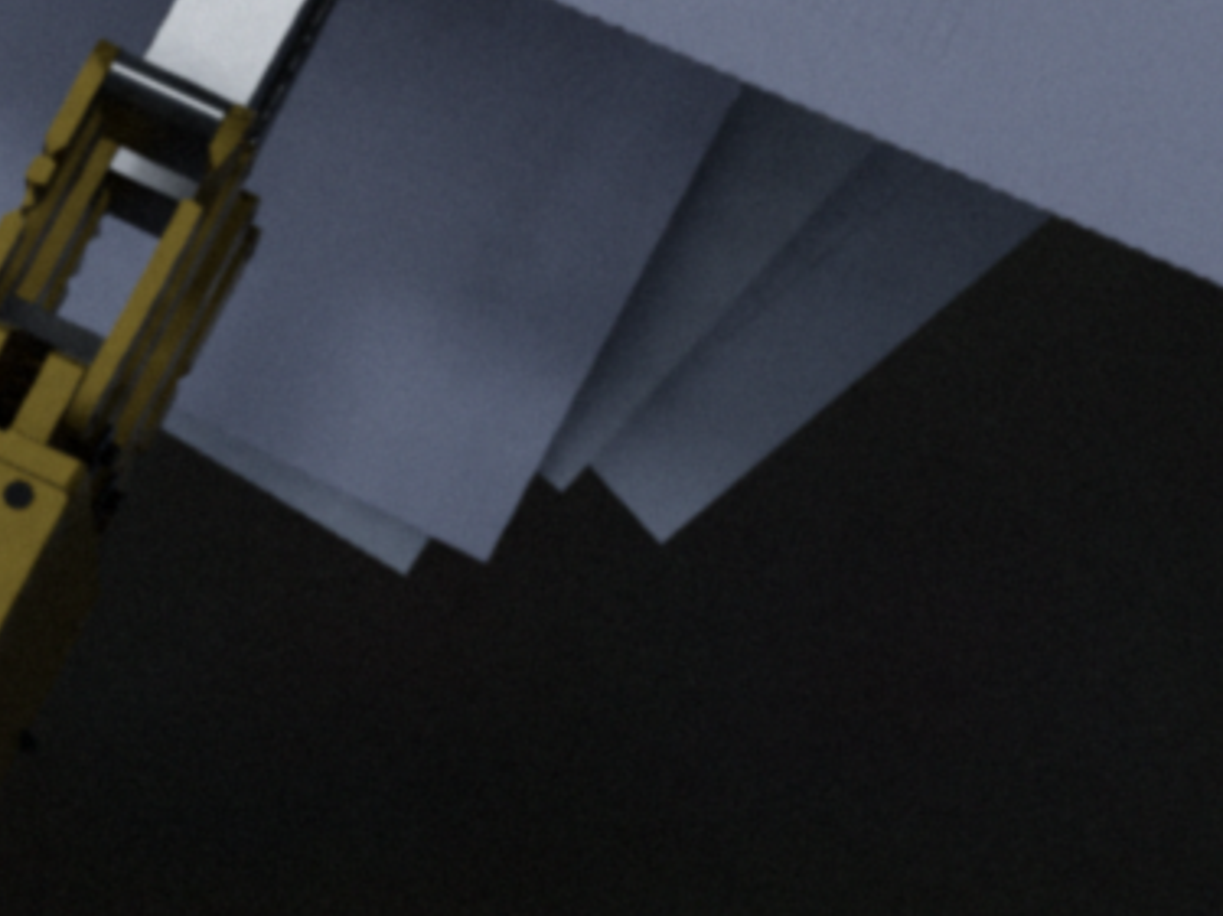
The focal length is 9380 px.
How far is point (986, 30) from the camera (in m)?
1.719
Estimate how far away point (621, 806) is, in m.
2.542
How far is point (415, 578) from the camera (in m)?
2.562
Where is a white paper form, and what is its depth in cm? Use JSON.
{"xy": [872, 265], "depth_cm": 182.5}
